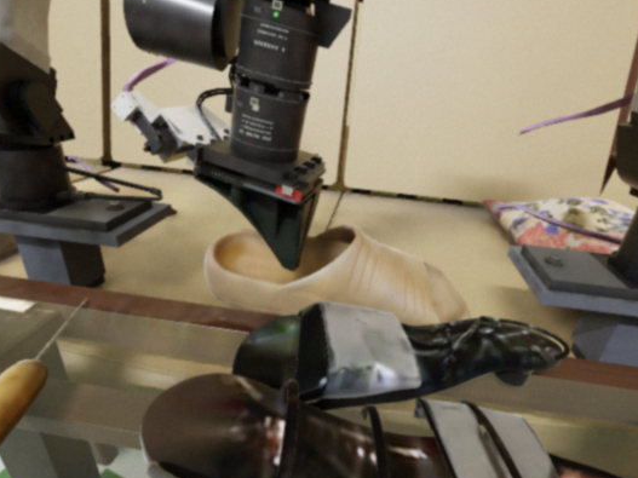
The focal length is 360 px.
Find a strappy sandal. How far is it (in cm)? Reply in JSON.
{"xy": [312, 352], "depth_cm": 20.5}
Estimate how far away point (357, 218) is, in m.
0.739
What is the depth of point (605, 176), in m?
0.867
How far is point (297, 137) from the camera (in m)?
0.286
